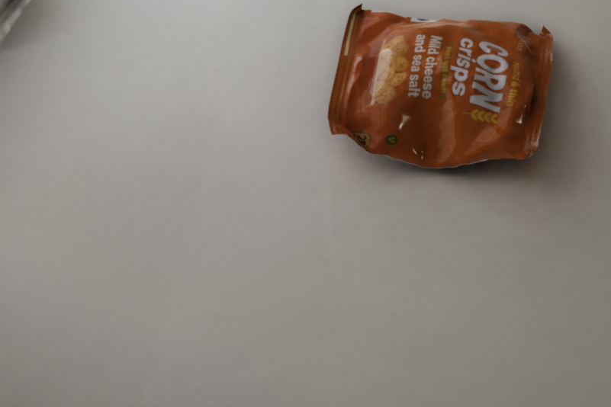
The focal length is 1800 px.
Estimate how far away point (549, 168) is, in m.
1.22
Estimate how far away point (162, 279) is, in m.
1.17
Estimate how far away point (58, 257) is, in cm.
119.0
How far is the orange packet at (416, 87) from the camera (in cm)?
124.8
